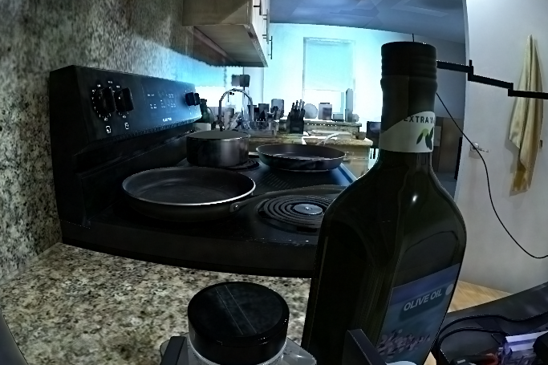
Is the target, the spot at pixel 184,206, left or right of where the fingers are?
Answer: left
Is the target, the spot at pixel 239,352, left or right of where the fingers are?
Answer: left
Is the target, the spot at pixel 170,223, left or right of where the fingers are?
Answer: left
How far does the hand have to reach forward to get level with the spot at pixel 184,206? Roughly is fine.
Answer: 37 cm
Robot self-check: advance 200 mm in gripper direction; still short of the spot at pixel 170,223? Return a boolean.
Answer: true
